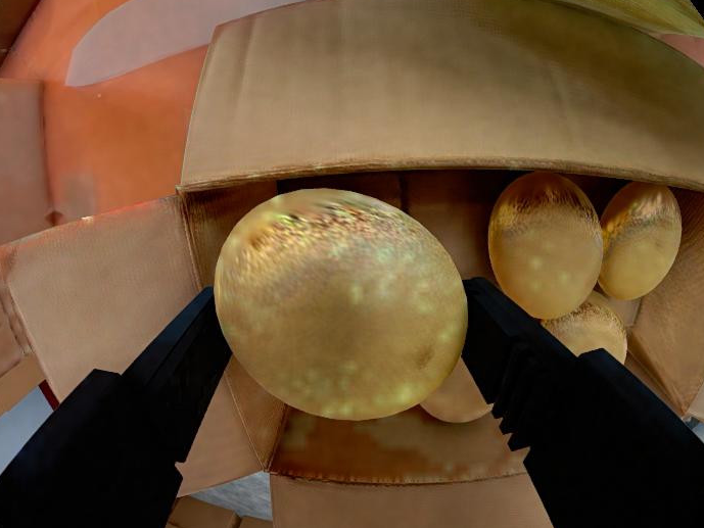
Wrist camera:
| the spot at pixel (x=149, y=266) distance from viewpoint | 0.063 metres |
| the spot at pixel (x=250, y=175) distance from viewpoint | 0.060 metres |
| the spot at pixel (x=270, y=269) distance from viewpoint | 0.046 metres |
